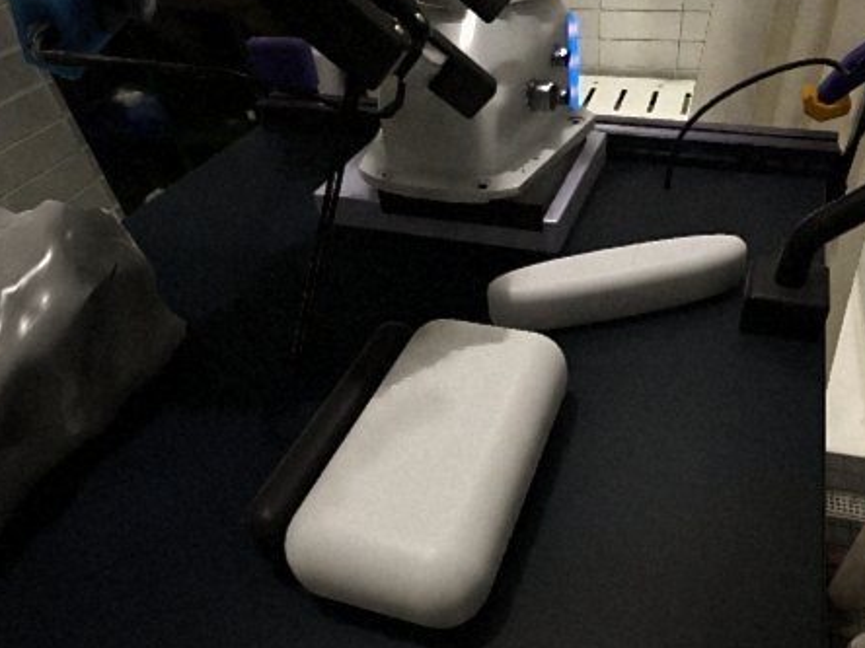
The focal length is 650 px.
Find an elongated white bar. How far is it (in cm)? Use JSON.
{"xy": [649, 279], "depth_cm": 42.3}
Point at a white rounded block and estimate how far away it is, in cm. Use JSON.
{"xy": [449, 438], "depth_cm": 30.7}
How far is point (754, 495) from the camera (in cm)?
33.6
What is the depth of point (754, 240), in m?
0.506
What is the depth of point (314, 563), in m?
0.274
